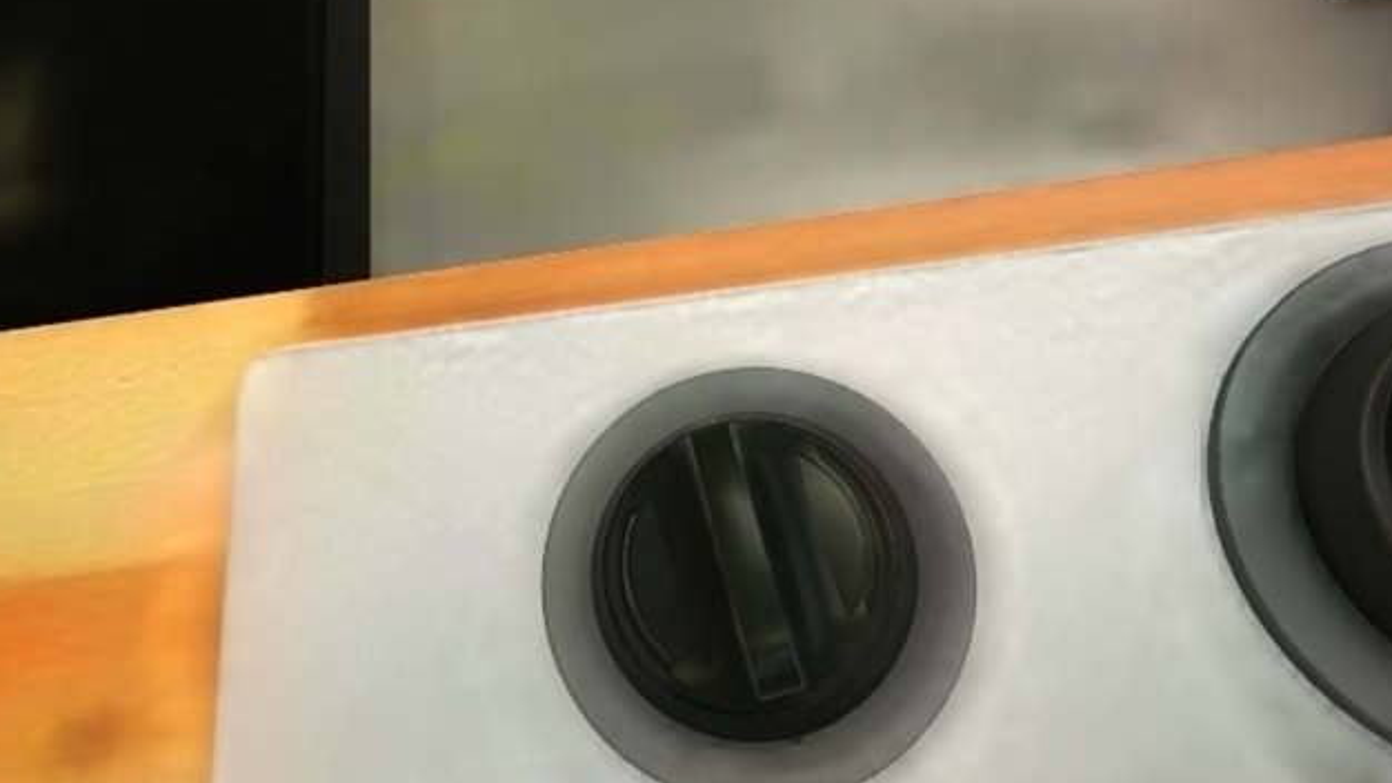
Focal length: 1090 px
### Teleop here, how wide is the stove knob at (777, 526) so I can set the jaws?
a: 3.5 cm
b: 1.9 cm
a

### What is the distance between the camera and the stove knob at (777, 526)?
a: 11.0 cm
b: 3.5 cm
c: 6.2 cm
a

